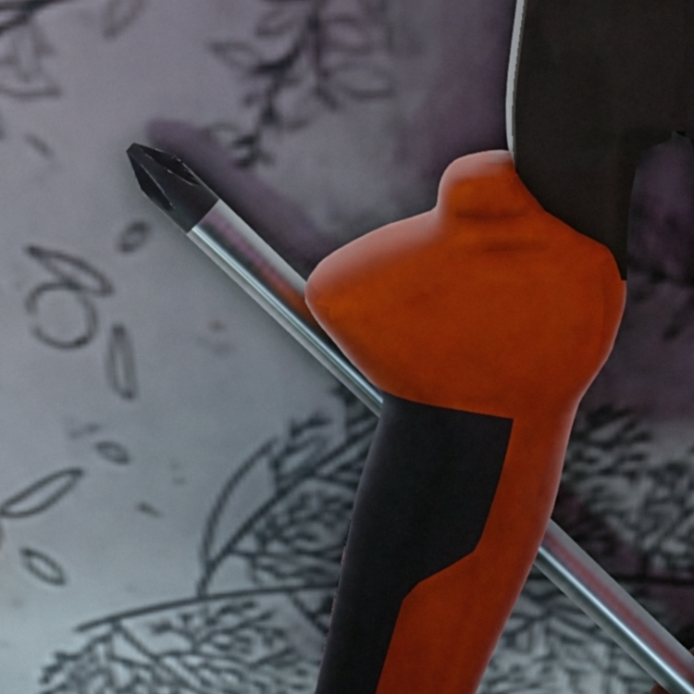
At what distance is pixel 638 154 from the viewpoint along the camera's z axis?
0.069 metres

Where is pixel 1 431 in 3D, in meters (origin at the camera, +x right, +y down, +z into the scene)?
(-0.032, 0.008, 0.098)

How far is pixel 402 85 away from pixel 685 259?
28mm

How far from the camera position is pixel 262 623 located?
10.7 cm

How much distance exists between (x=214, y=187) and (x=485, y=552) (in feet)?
0.122

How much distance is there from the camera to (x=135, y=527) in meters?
0.103

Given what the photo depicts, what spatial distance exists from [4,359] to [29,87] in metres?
0.024

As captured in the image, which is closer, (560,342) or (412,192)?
(560,342)

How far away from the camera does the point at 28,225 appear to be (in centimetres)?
9.0

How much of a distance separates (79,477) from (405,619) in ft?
0.124

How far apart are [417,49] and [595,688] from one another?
0.220 feet

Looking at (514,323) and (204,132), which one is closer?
(514,323)

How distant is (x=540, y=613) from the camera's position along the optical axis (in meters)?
0.107

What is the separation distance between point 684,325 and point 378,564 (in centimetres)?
3.7

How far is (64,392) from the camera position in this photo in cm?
9.7

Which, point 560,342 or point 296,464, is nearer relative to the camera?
point 560,342

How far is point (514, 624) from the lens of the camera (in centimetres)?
10.8

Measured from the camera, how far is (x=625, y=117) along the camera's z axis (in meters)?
0.069

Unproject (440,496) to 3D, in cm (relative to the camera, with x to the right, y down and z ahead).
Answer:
(0.6, 1.0, 7.2)

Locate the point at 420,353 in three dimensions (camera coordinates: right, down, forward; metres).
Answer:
(0.005, 0.000, 0.068)

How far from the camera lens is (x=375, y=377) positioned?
0.230 feet
